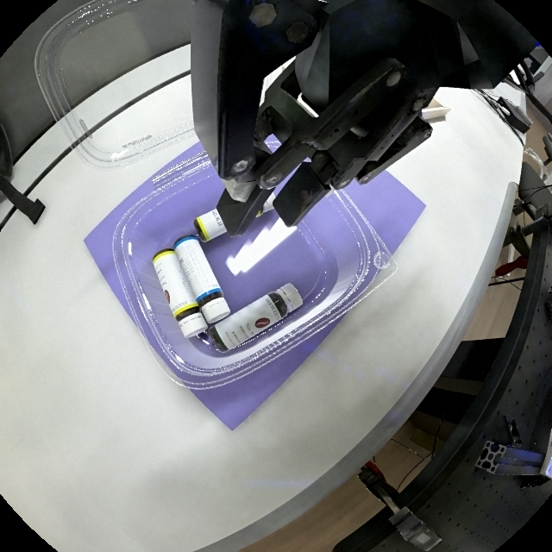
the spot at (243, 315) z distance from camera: 18.5 centimeters
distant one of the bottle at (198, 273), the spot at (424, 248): The spot at (424, 248)
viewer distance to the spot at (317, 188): 12.2 centimeters
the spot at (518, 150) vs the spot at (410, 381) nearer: The spot at (410, 381)
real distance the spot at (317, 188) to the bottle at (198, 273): 11.8 centimeters
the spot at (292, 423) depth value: 18.8 centimeters
